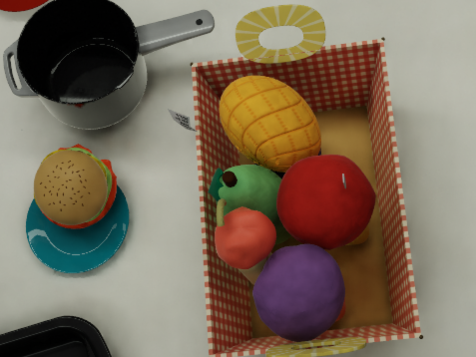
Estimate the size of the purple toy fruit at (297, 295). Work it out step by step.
Real size ≈ 7.9 cm
Endpoints: (277, 334), (323, 249)
Size in the image = √((323 - 277)² + (334 - 249)²) = 97 px
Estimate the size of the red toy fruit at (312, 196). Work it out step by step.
Real size ≈ 8.1 cm
Endpoints: (278, 188), (373, 212)
Size in the image = √((373 - 278)² + (212 - 188)²) = 98 px
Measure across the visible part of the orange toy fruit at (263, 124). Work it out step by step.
Real size ≈ 7.2 cm
Endpoints: (231, 141), (306, 102)
Size in the image = √((306 - 231)² + (141 - 102)²) = 85 px
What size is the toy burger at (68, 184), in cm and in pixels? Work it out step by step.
Real size ≈ 7.6 cm
Endpoints: (38, 169), (111, 206)
Size in the image = √((111 - 38)² + (206 - 169)²) = 82 px
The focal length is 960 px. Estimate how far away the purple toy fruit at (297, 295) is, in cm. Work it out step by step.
Distance from the camera = focal length × real size / size in the image = 960 × 7.9 / 97 = 78.2 cm
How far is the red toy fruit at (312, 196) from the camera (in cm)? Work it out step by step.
Distance from the camera = focal length × real size / size in the image = 960 × 8.1 / 98 = 79.3 cm
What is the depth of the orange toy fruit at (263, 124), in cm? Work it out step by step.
Distance from the camera = focal length × real size / size in the image = 960 × 7.2 / 85 = 81.3 cm
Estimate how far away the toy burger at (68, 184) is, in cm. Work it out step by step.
Distance from the camera = focal length × real size / size in the image = 960 × 7.6 / 82 = 89.0 cm
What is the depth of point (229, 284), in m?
0.844
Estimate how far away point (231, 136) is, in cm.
81.8
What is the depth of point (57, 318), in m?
0.877
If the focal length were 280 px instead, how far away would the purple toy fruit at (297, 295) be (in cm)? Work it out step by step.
Distance from the camera = focal length × real size / size in the image = 280 × 7.9 / 97 = 22.8 cm
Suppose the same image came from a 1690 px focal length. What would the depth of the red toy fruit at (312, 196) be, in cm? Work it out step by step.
Distance from the camera = focal length × real size / size in the image = 1690 × 8.1 / 98 = 139.7 cm
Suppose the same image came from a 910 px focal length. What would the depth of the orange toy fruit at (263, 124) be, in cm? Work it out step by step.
Distance from the camera = focal length × real size / size in the image = 910 × 7.2 / 85 = 77.1 cm
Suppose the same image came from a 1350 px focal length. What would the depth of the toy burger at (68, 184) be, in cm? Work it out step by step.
Distance from the camera = focal length × real size / size in the image = 1350 × 7.6 / 82 = 125.1 cm
